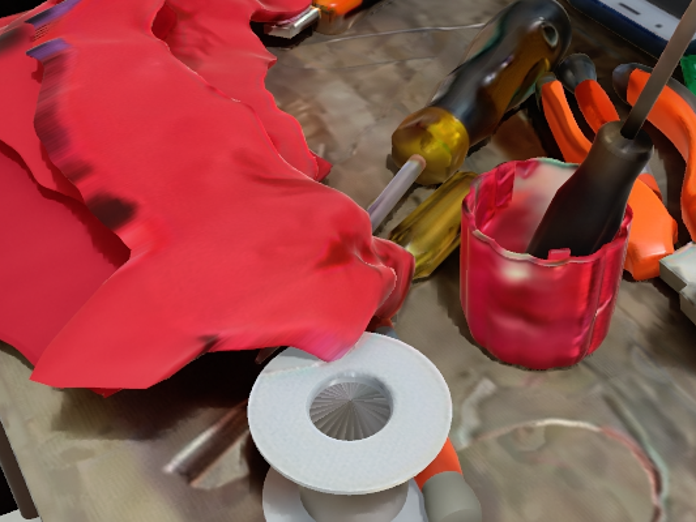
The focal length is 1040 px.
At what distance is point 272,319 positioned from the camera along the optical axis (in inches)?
10.88

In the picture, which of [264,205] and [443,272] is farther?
[443,272]

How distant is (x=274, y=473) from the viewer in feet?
0.996

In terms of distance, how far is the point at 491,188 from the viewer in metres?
0.332

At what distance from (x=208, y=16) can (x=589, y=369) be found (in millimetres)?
210

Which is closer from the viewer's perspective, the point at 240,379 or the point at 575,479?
the point at 575,479

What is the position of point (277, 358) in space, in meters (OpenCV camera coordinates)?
(-0.019, 0.027, 0.283)

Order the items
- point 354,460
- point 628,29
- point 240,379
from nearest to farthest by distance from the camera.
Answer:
point 354,460 → point 240,379 → point 628,29

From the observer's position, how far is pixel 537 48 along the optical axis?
1.393 feet

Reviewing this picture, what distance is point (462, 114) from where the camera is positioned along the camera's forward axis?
15.63 inches

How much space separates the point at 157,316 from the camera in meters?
0.279

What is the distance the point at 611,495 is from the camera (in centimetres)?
29.9

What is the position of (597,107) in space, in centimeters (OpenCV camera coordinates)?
(9.9, -6.1, 41.6)

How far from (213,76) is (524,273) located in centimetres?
14.5

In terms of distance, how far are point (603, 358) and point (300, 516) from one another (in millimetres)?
113

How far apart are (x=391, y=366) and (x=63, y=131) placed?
137 millimetres

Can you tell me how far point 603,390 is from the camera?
327 mm
